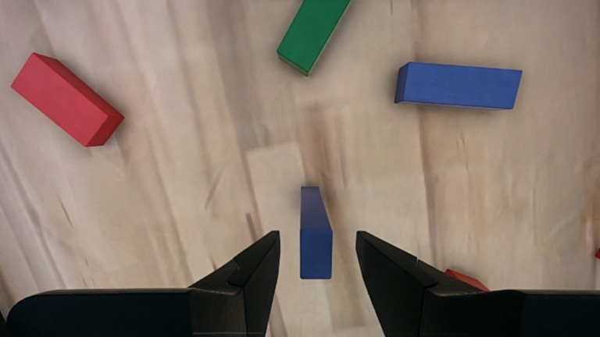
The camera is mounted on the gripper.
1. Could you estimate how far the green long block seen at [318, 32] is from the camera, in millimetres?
133
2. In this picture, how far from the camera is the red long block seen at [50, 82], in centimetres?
14.0
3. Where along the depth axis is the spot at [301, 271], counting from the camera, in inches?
3.8
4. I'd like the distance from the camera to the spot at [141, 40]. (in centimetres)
14.9
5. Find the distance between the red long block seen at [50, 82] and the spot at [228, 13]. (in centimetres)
12.8
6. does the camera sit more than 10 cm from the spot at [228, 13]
Yes
